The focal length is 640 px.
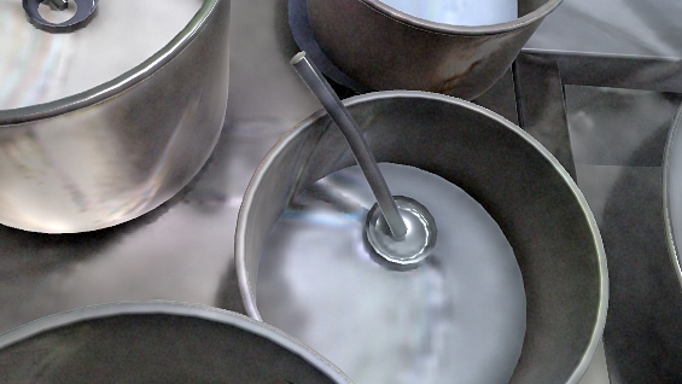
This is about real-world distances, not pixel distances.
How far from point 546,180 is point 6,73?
0.224m

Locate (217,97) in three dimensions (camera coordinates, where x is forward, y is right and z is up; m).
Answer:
(0.280, -0.053, 0.041)

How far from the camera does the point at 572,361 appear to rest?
0.224 metres

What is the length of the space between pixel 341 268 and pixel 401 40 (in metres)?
0.105

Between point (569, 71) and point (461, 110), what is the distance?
0.177 meters

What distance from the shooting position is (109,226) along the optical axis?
0.292 meters

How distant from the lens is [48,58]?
268 mm

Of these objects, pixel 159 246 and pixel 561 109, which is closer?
pixel 159 246

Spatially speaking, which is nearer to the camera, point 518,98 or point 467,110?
point 467,110

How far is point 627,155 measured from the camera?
0.407 m

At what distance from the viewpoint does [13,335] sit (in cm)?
16.9

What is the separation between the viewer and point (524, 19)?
0.283 metres

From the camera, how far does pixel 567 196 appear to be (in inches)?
9.90

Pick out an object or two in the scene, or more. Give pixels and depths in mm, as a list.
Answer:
- metal utensil [403,242]: 283 mm

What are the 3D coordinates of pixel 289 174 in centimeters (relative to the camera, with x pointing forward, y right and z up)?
(26.5, -2.1, 0.7)

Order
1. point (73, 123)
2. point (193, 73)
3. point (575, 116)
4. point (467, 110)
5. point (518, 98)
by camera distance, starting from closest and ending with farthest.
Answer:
1. point (73, 123)
2. point (193, 73)
3. point (467, 110)
4. point (518, 98)
5. point (575, 116)

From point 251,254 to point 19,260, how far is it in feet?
0.395

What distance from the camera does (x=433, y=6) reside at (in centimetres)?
35.2
